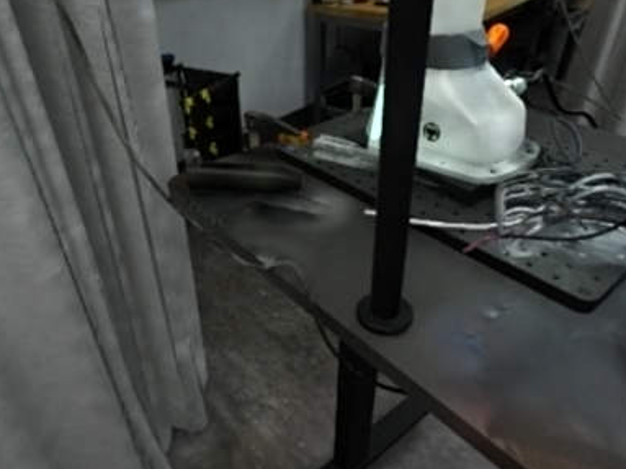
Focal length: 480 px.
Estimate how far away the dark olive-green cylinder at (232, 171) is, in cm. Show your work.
Actual size ≈ 15.2 cm
Opposite edges: (184, 169), (303, 176)
Apparent size = √((303 - 184)² + (176 - 169)²) = 119 px
Depth = focal length × actual size / apparent size = 480 × 15.2 / 119 = 61.3 cm
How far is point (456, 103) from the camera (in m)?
0.547
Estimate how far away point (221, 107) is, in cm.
225.5
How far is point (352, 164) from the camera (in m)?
0.646
